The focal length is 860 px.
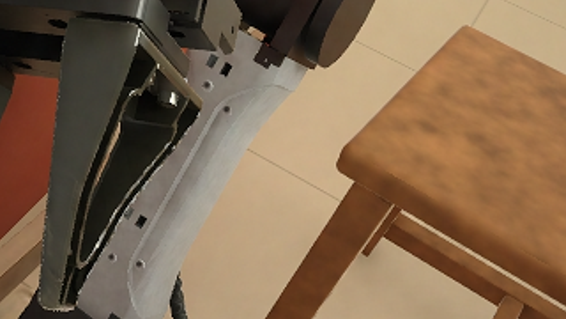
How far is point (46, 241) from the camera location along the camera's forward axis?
0.218 metres

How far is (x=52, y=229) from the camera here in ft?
0.713

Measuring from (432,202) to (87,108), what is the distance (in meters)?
0.346

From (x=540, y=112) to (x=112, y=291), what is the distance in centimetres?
32.7

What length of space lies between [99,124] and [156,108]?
0.042m

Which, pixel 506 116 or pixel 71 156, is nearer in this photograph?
pixel 71 156

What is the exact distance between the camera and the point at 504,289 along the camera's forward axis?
31.06 inches

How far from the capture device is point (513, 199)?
543 millimetres

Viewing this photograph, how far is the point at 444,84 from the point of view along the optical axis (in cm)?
62.2

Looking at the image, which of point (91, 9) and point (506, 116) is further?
point (506, 116)

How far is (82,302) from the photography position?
1.676ft

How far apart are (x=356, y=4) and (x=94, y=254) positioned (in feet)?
0.959

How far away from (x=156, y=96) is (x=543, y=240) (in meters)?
0.336

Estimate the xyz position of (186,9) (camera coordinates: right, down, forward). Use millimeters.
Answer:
(-29, -45, 257)

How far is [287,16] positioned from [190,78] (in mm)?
67

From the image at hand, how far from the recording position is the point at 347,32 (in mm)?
508

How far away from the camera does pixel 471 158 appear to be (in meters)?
0.563

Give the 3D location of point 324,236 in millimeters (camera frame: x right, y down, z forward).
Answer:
(27, 51, 575)

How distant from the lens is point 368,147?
54.3 centimetres

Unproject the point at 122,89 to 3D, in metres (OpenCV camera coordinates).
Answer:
(-0.041, -0.018, 0.217)
